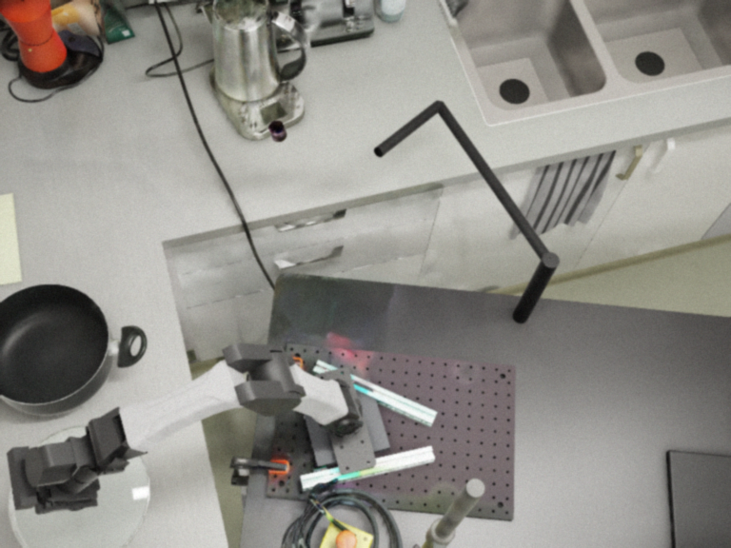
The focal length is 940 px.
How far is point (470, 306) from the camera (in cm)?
193.0
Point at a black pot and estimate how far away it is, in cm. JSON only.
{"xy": [49, 348], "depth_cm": 185.2}
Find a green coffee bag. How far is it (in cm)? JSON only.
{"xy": [110, 9], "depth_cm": 208.7}
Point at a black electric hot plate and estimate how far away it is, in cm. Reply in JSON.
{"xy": [88, 54], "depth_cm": 213.8}
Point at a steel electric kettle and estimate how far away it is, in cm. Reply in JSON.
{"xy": [246, 76], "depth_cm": 202.9}
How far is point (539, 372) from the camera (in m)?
1.88
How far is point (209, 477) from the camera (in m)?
1.77
